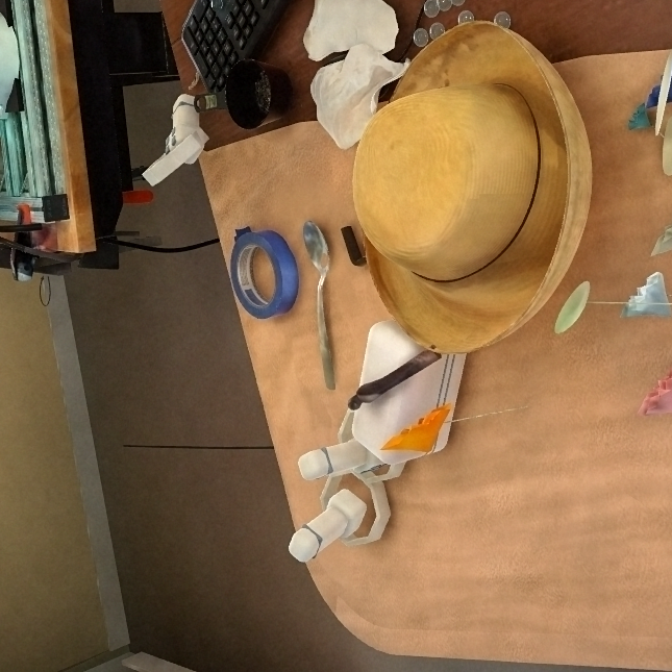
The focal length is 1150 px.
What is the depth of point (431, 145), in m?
0.99
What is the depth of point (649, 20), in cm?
95.8
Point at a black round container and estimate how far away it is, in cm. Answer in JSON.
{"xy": [244, 72], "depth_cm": 135.2}
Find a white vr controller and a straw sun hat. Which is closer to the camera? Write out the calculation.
White vr controller: at (333, 522), depth ≈ 127.7 cm
Straw sun hat: at (478, 172), depth ≈ 97.0 cm
Compare the depths: 97.0 < 127.7
Closer to the camera: straw sun hat
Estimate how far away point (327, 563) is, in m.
1.43
